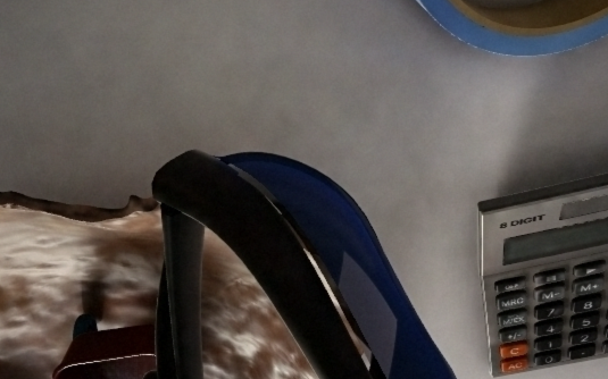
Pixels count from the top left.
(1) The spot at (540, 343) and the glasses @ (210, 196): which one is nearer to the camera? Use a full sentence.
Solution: Out of the spot at (540, 343) and the glasses @ (210, 196), closest to the camera is the glasses @ (210, 196).
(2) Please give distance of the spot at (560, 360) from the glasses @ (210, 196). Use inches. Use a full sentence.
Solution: The glasses @ (210, 196) lies at a distance from the spot at (560, 360) of about 10.7 inches.
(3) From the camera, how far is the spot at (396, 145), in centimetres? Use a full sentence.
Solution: From where the picture was taken, the spot at (396, 145) is about 20.4 centimetres away.
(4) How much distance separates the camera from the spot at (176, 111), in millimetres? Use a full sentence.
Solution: From the viewpoint of this photo, the spot at (176, 111) is 193 millimetres away.
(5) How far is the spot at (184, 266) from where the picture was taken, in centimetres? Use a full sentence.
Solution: The camera is separated from the spot at (184, 266) by 7.5 centimetres.
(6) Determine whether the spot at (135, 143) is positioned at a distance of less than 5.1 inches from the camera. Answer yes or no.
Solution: No.
